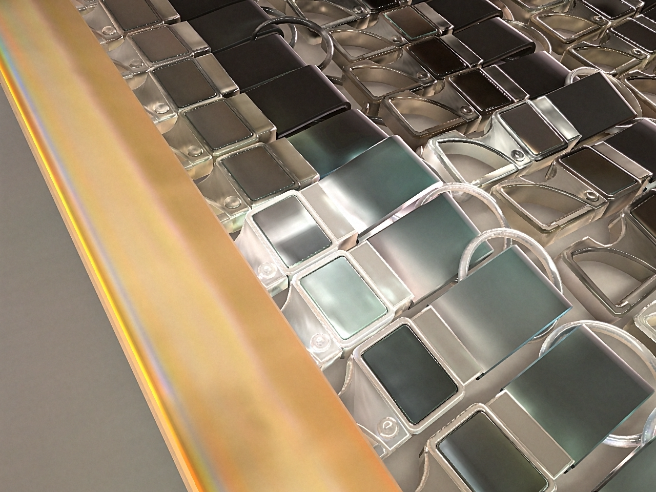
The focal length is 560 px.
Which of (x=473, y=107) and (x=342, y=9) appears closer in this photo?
(x=473, y=107)

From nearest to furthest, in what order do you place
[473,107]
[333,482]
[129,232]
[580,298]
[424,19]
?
[333,482], [129,232], [580,298], [473,107], [424,19]

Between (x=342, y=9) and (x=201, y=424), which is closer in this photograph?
(x=201, y=424)

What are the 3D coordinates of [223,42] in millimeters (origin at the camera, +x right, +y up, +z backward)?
(-38, 73, -203)

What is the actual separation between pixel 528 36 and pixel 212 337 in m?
0.206

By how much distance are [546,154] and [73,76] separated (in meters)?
0.140

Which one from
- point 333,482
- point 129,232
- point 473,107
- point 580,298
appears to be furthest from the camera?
point 473,107

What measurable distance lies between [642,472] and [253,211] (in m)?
0.106

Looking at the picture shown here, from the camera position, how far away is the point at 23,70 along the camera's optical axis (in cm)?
14.8

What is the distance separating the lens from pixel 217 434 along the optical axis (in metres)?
0.091

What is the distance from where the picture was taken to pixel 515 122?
0.599 ft

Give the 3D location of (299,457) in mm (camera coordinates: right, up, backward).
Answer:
(-5, -34, -89)

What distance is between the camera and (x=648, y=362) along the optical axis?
0.134m

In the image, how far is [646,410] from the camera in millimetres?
134

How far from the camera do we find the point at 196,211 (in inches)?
4.76

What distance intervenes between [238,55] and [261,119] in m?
0.036

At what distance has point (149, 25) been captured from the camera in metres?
0.206

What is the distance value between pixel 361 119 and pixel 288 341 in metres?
0.095

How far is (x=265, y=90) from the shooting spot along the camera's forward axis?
184 mm

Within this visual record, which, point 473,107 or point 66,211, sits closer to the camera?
point 66,211

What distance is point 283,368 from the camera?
0.325 ft

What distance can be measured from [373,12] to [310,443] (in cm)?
18.8

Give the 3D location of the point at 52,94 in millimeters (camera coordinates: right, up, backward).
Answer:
(-70, 38, -142)
